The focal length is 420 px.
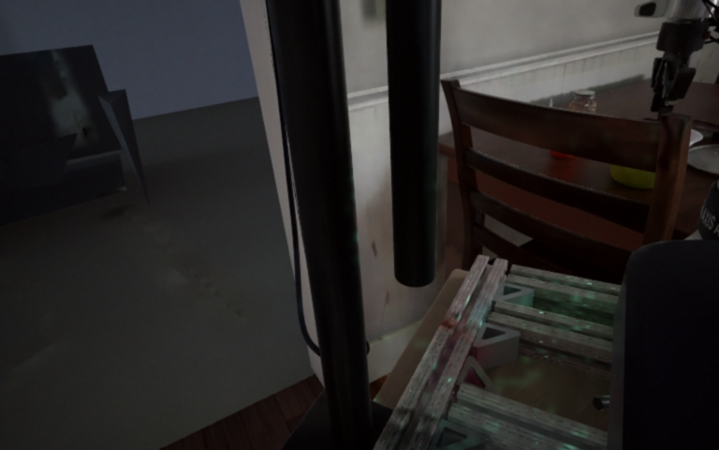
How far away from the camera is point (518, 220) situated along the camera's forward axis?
81.7 centimetres

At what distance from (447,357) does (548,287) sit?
0.154 meters

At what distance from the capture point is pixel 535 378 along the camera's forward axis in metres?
0.410

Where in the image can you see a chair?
[564,246]

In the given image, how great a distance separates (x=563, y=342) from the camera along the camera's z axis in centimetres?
40.6

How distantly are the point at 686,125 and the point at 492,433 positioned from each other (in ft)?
1.433

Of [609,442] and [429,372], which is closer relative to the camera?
[609,442]

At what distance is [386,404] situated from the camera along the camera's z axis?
15.67 inches

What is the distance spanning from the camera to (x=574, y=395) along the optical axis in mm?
390

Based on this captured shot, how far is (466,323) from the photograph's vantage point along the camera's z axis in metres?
0.434

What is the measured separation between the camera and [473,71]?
1.090m

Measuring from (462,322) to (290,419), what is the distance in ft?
3.273

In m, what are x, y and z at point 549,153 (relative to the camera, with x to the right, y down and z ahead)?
(0.426, -0.161, 0.944)

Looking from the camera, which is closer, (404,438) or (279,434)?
(404,438)

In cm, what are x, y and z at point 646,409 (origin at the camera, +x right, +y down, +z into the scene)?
(7.2, 4.6, 10.5)

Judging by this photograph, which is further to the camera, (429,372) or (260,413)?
(260,413)

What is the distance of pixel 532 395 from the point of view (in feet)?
1.292

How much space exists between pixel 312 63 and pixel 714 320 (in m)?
0.181
